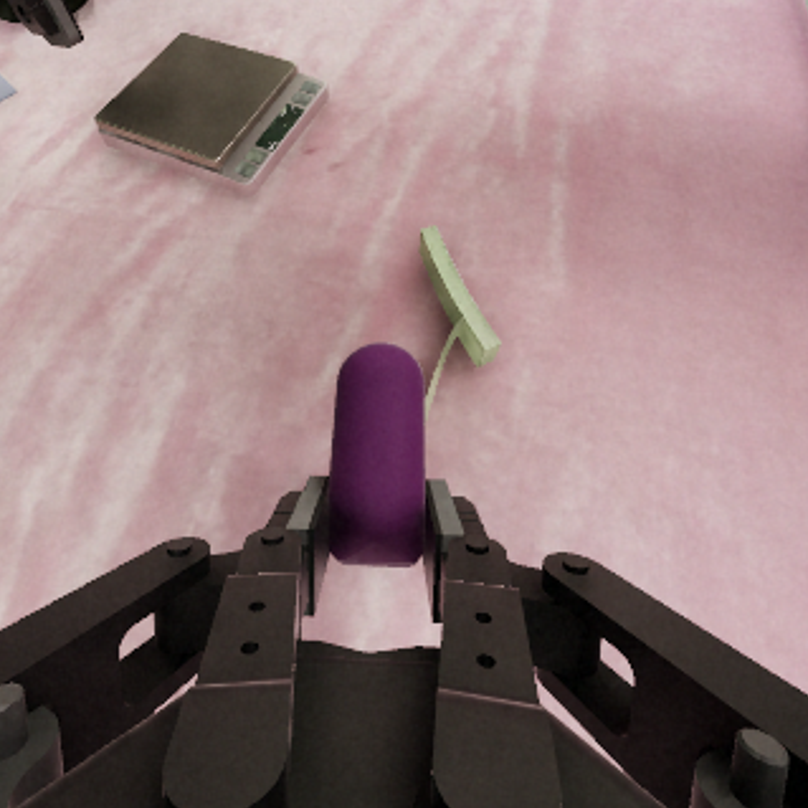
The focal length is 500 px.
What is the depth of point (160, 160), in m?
0.310
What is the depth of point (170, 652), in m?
0.099
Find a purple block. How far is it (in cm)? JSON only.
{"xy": [393, 482], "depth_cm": 12.3}
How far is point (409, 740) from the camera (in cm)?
6.1
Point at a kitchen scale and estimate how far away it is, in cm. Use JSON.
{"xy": [234, 122], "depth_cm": 30.1}
